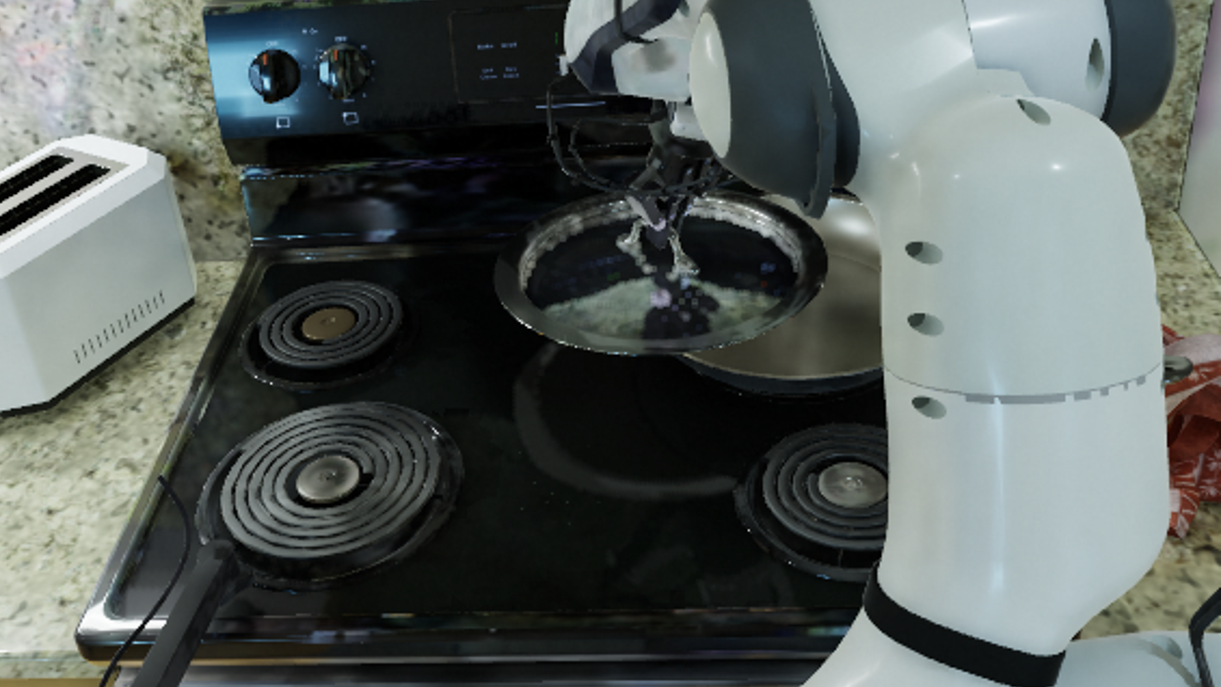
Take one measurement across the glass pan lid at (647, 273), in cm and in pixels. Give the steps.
Physical size: about 30.9 cm
Endpoints: (495, 279), (827, 266)
Size in the image = sqrt((827 - 495)^2 + (279 - 266)^2) = 332 px
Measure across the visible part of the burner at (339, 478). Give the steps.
Physical size: about 19.0 cm
Endpoints: (222, 518), (436, 446)
Size in the image = sqrt((436 - 222)^2 + (518 - 446)^2) = 226 px
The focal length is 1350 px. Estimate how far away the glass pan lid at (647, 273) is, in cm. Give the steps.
Depth = focal length * physical size / size in the image = 1350 * 30.9 / 332 = 125.6 cm
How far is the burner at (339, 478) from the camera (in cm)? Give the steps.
Depth = focal length * physical size / size in the image = 1350 * 19.0 / 226 = 113.5 cm
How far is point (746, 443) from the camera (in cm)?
116.9
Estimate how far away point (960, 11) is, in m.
0.577
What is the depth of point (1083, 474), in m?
0.520
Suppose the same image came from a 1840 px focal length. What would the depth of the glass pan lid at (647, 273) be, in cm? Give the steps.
Depth = focal length * physical size / size in the image = 1840 * 30.9 / 332 = 171.3 cm
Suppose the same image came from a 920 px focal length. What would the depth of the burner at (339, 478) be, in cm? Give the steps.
Depth = focal length * physical size / size in the image = 920 * 19.0 / 226 = 77.3 cm
